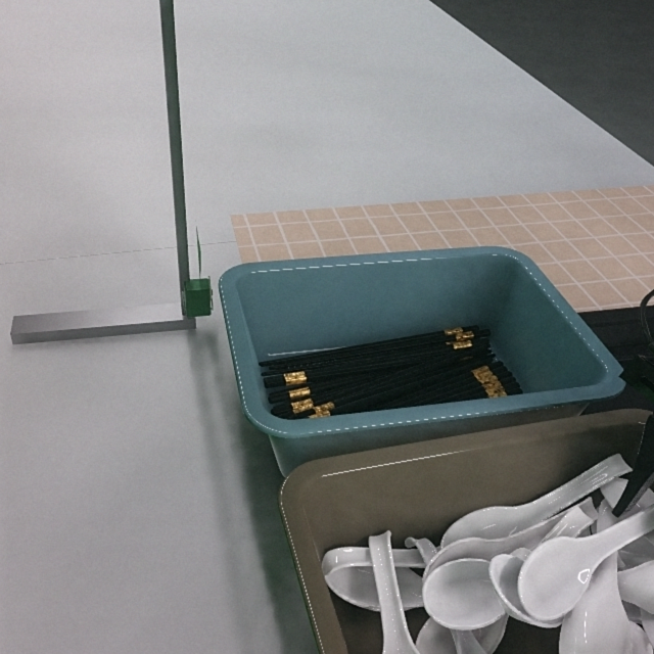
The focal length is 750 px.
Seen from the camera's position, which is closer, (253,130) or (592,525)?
(592,525)

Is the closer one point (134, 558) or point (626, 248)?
point (134, 558)

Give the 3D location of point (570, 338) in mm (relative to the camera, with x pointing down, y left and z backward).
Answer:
(10, -207, -635)

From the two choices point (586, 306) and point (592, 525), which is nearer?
point (592, 525)

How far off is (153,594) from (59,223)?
0.543 metres

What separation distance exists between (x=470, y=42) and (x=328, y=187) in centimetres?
81.5

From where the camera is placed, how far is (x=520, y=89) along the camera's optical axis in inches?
55.31

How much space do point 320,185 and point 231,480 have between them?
21.36 inches

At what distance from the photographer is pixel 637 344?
2.509 feet

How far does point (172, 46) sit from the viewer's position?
58.0 cm

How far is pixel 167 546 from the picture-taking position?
54.1cm

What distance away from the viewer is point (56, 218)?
91.6cm

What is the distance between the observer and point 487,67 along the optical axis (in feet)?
4.922

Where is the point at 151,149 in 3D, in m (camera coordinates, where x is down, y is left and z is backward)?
(-0.259, 0.256, -1.093)

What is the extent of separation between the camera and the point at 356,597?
1.656 feet

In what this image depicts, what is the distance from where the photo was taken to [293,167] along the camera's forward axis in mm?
1073

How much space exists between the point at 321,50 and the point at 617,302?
944 millimetres
